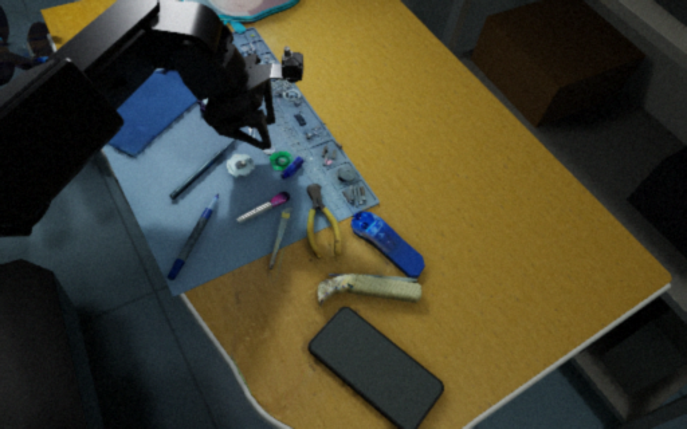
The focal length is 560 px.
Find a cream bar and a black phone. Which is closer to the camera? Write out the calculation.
Cream bar: at (408, 295), depth ≈ 72.7 cm
Black phone: at (403, 401), depth ≈ 65.6 cm
Comparison: 65.6 < 72.7
Closer to the camera: black phone
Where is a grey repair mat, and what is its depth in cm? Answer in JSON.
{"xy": [172, 233], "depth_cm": 75.1}
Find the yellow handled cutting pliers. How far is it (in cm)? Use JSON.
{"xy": [320, 205], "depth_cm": 79.3}
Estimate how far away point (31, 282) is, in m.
1.34
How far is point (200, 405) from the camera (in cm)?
146.0
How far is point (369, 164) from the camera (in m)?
0.86
